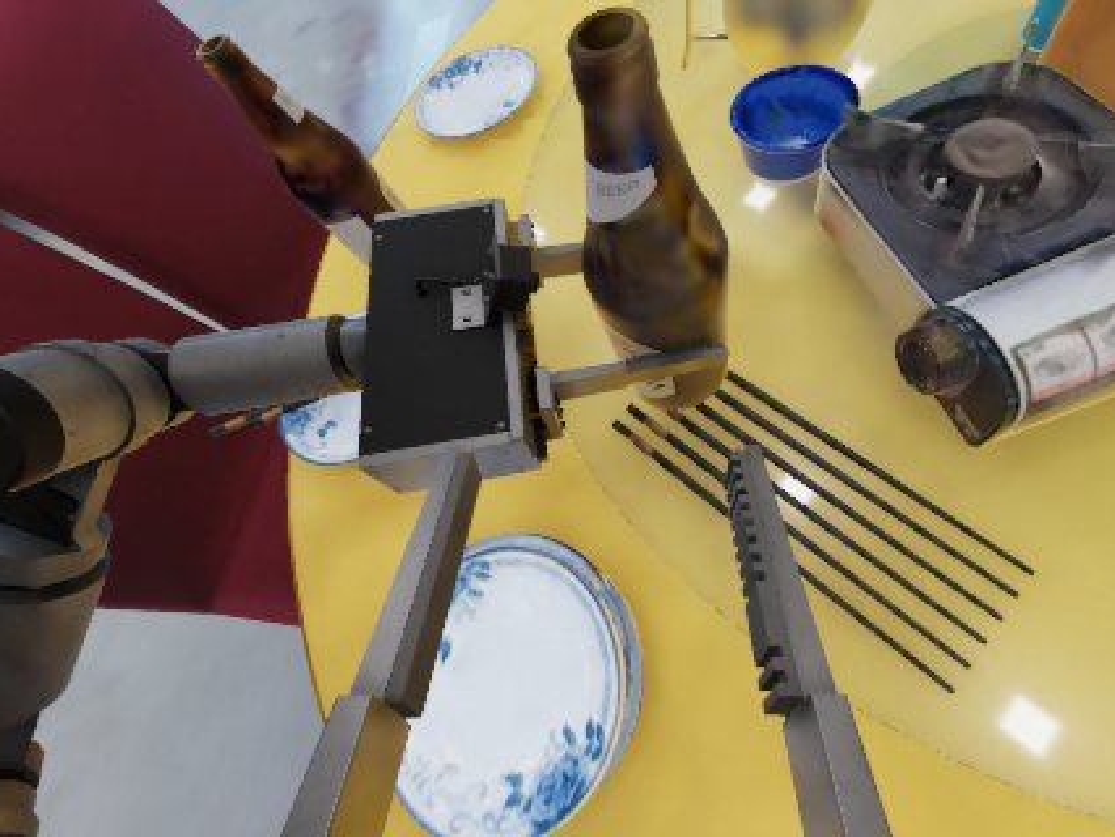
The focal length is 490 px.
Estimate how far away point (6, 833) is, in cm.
27.1
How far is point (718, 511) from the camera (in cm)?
33.9
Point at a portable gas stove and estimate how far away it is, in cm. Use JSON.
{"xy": [1079, 226], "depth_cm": 28.8}
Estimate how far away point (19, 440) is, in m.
0.19
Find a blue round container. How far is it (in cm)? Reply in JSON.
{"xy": [802, 124], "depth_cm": 44.8}
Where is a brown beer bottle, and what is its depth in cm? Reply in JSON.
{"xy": [655, 247], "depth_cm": 20.4}
